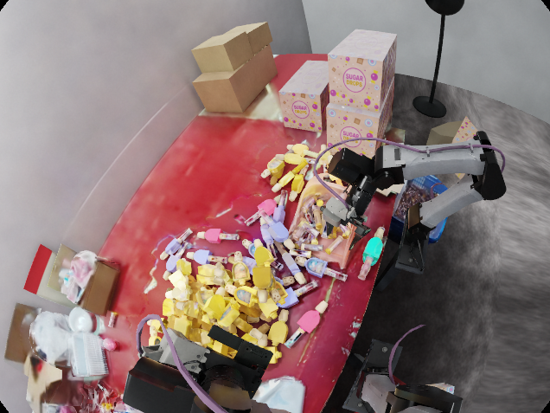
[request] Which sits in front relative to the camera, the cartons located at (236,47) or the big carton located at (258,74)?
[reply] Looks like the cartons.
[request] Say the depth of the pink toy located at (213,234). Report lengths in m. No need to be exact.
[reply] 0.84 meters.
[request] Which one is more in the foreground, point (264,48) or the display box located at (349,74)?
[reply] The display box located at (349,74) is nearer.
